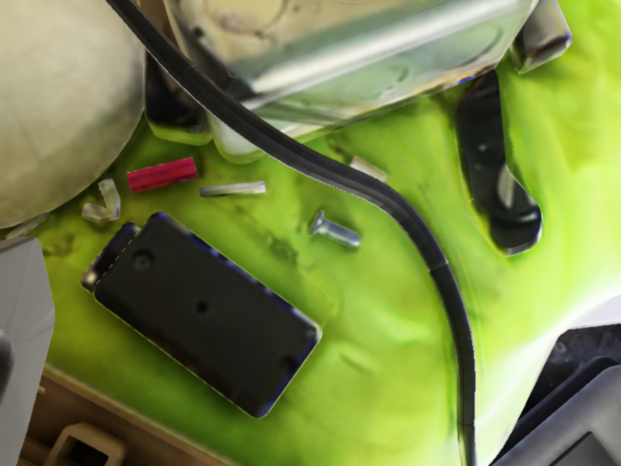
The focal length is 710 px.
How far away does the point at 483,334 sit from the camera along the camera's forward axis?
21.7 cm

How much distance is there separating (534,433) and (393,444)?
1.012 m

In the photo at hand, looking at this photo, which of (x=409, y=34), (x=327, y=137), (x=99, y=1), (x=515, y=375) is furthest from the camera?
(x=515, y=375)

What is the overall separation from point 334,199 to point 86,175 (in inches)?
3.01

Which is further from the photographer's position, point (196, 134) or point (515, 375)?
point (515, 375)

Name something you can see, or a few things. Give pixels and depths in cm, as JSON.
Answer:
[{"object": "black cord", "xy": [163, 46], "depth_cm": 17.1}, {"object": "small metal screw", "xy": [334, 230], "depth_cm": 21.9}, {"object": "small bent strip", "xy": [110, 190], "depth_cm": 21.9}, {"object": "thin whitish bar", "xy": [251, 189], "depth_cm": 22.2}, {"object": "small red bar", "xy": [171, 172], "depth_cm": 21.8}, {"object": "black rectangular box", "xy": [154, 281], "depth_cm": 19.7}]

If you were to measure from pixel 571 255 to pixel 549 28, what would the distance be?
7.4cm

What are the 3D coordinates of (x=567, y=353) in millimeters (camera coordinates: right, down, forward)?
(473, 221, 1318)

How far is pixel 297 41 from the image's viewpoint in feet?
0.609

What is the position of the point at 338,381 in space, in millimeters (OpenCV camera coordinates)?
(8, 44, 210)

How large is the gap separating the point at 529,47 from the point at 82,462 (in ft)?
0.582

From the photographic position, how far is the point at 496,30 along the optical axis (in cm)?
20.1

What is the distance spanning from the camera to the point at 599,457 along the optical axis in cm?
108.3

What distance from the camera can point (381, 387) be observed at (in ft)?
0.682

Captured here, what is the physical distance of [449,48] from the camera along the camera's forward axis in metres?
0.201

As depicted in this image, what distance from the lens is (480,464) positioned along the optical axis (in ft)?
0.965

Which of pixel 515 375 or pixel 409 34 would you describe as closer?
pixel 409 34

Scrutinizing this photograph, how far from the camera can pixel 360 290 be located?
21.8cm
